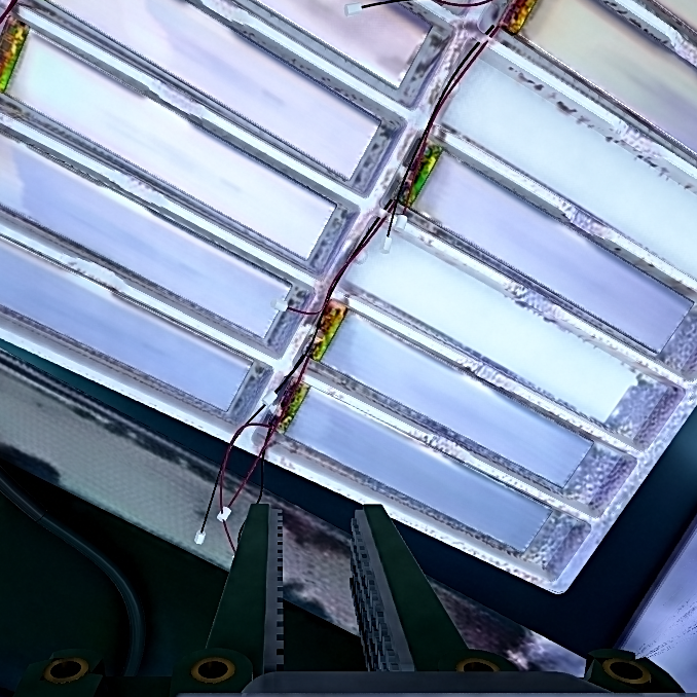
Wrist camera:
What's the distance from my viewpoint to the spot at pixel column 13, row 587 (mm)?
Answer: The depth is 306 millimetres.
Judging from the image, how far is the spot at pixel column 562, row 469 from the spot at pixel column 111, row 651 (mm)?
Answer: Best guess: 226 millimetres.
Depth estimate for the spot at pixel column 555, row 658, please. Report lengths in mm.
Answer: I'd estimate 339 millimetres.
